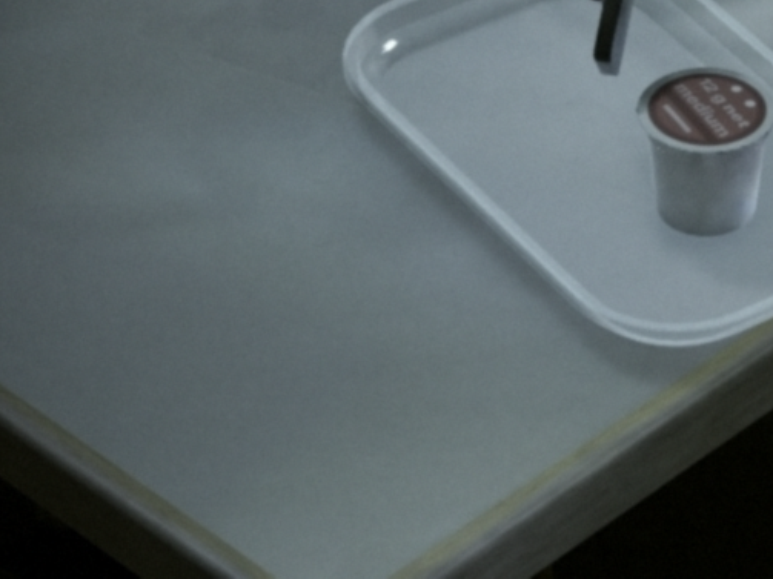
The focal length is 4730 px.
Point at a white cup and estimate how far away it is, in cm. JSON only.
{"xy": [696, 111], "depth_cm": 169.8}
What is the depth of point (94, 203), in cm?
172.6
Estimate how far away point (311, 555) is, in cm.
158.0
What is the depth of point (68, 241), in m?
1.708
